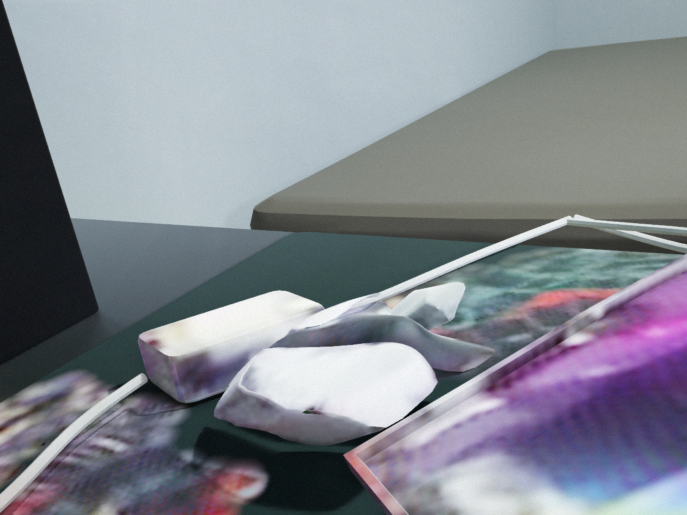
less depth (the spot at (94, 118) vs the spot at (564, 133)):
The spot at (94, 118)
less depth (the spot at (629, 233) vs the spot at (316, 404)):
The spot at (316, 404)
less depth (the spot at (206, 439) vs the spot at (55, 352)):
The spot at (206, 439)
the spot at (441, 288) depth:
29.7 cm
